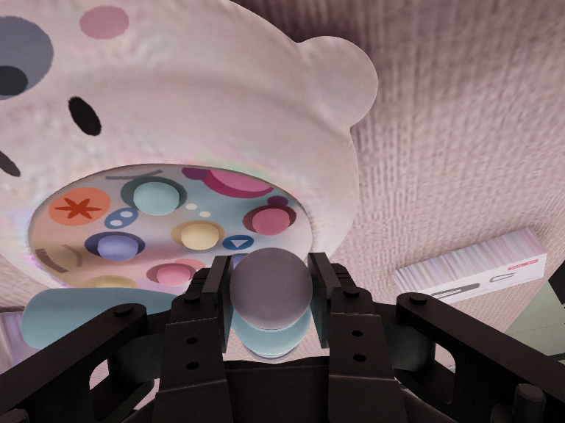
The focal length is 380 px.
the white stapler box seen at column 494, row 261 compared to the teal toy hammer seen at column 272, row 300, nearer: The teal toy hammer
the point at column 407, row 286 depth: 36.0 centimetres
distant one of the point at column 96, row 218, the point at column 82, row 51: The point at column 96, row 218
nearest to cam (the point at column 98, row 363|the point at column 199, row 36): The point at column 98, row 363
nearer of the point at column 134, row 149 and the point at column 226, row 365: The point at column 226, row 365
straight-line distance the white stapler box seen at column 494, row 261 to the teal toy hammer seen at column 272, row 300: 27.4 centimetres
